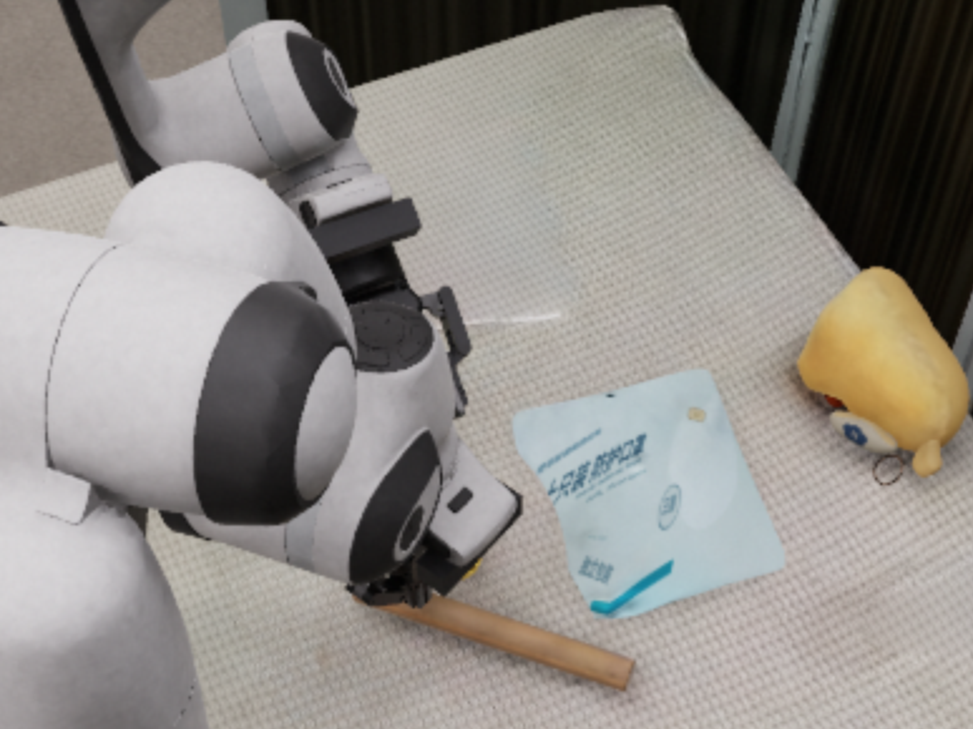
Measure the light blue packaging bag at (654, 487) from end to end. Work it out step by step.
True size ≈ 17.9 cm
Edge pixels: (560, 527), (741, 452)
Apparent size = √((741 − 560)² + (527 − 452)²) = 196 px
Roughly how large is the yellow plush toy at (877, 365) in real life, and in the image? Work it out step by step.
True size ≈ 17.5 cm
Edge pixels: (832, 298), (942, 463)
Apparent size = √((942 − 832)² + (463 − 298)²) = 198 px
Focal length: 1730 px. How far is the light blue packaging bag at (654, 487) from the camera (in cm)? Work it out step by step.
Depth = focal length × true size ÷ apparent size = 1730 × 17.9 ÷ 196 = 158.0 cm
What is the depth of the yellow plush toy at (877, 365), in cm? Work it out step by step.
Depth = focal length × true size ÷ apparent size = 1730 × 17.5 ÷ 198 = 152.9 cm
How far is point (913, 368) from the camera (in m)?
1.480
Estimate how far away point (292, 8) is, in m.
2.366
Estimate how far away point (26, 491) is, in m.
0.724
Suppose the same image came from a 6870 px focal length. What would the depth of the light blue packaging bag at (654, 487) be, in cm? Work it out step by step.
Depth = focal length × true size ÷ apparent size = 6870 × 17.9 ÷ 196 = 627.4 cm
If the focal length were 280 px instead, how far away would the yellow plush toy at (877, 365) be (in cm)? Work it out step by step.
Depth = focal length × true size ÷ apparent size = 280 × 17.5 ÷ 198 = 24.7 cm
